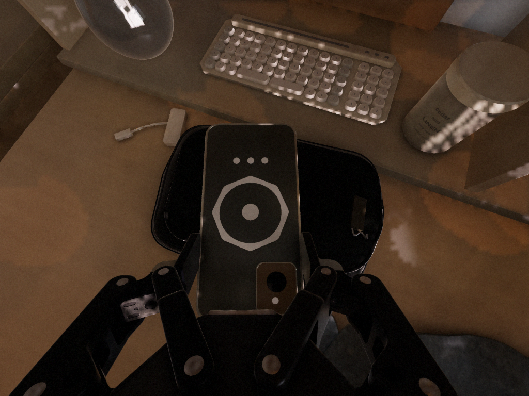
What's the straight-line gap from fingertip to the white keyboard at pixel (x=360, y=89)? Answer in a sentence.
The fingertips are 27.3 cm from the white keyboard at pixel (x=360, y=89).
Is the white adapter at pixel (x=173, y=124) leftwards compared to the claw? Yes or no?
yes
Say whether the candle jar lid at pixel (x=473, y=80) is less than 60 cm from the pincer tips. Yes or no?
yes
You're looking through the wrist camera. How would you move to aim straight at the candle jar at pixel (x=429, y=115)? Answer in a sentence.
Move 19.3 cm right and 7.7 cm up.
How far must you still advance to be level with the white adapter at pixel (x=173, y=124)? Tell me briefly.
About 19.3 cm.
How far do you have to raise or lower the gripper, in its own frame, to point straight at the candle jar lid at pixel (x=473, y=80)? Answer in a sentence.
For the arm to point straight at the candle jar lid at pixel (x=473, y=80), its up/down shift in the gripper frame is 11.1 cm up.
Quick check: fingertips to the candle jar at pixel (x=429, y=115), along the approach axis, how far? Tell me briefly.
12.3 cm in the pointing direction.
